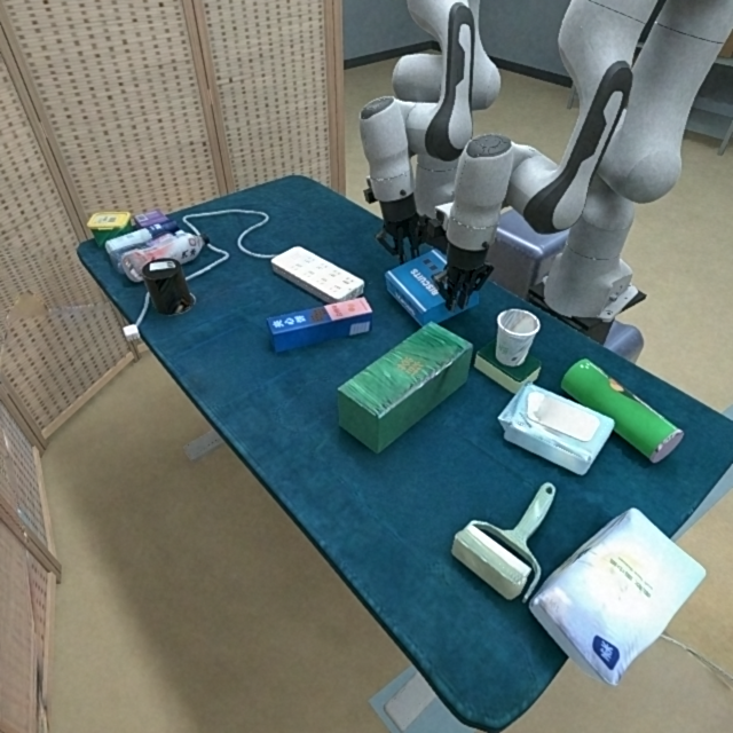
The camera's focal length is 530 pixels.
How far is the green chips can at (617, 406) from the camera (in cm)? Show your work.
Real size ≈ 19.0 cm
Edge pixels: (570, 368), (661, 441)
Size in the image = √((661 - 570)² + (441 - 368)²) = 117 px
Distance from the camera = focal length · real size / size in the image = 530 · 19.0 / 117 = 86.1 cm
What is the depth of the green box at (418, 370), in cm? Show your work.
Real size ≈ 26.5 cm
Edge pixels: (346, 430), (459, 337)
Size in the image = √((459 - 346)² + (430 - 337)²) = 146 px
Distance from the camera = focal length · real size / size in the image = 530 · 26.5 / 146 = 96.2 cm
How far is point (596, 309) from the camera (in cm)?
113.9
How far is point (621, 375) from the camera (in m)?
1.04
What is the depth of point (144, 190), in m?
1.77
